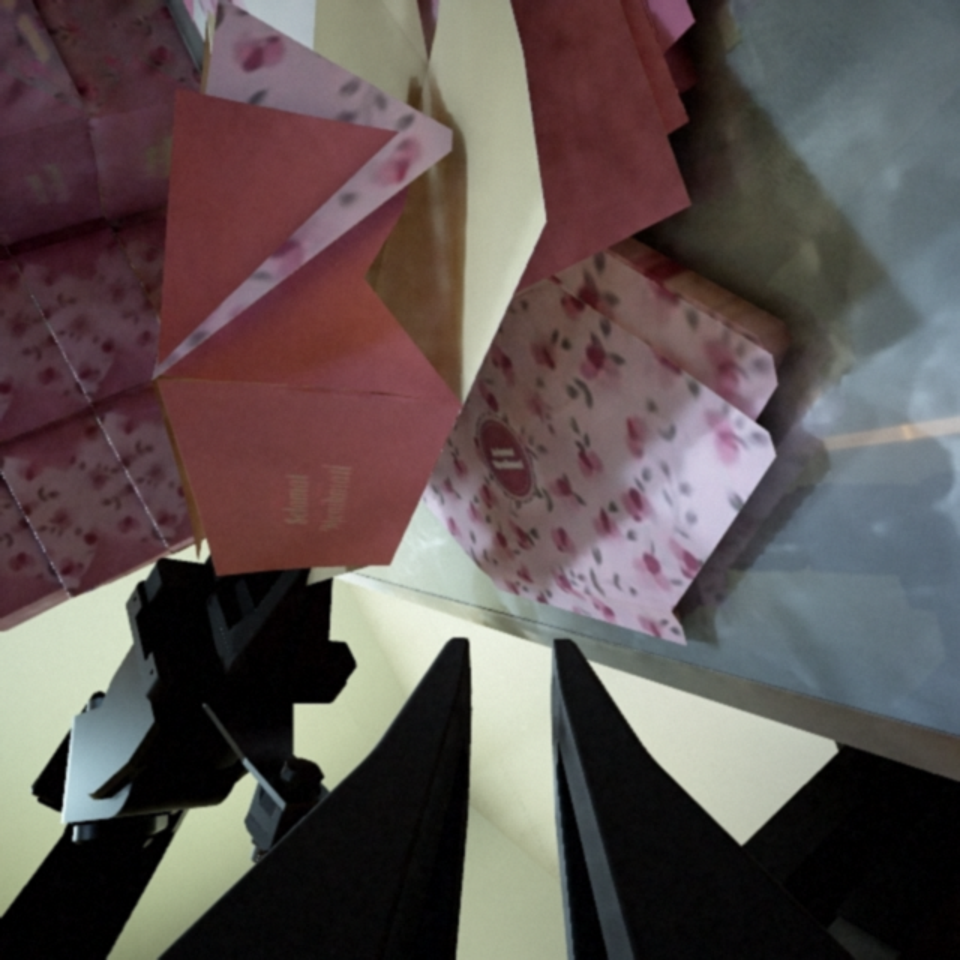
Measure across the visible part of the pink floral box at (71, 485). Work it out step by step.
True size ≈ 11.8 cm
Edges: (42, 432), (121, 577)
Size in the image = √((121 - 42)² + (577 - 432)²) = 165 px
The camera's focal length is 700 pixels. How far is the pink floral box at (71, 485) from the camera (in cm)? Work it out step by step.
Distance = focal length · true size / size in the image = 700 · 11.8 / 165 = 50.1 cm
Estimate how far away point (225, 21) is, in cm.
18.6
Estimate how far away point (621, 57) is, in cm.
15.5
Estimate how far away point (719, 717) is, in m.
1.66
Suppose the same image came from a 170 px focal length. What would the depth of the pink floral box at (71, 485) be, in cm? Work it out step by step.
Distance = focal length · true size / size in the image = 170 · 11.8 / 165 = 12.2 cm
